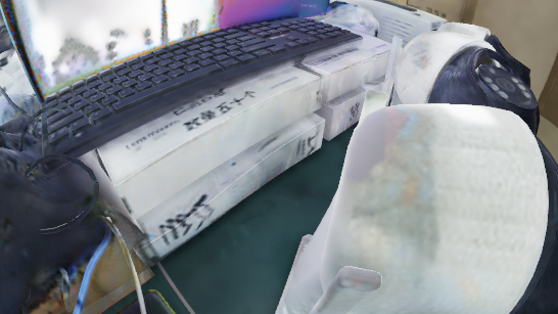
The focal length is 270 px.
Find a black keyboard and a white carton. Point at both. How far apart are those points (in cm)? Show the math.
Black keyboard: at (251, 51), depth ≈ 31.1 cm
White carton: at (152, 146), depth ≈ 20.0 cm
Difference across the image ≈ 13.7 cm
Depth difference = 31.1 - 20.0 = 11.1 cm
Straight-line distance = √(difference across the image² + depth difference²) = √(13.7² + 11.1²) = 17.6 cm
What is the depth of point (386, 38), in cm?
50.7
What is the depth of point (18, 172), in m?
0.130
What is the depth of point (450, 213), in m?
0.069
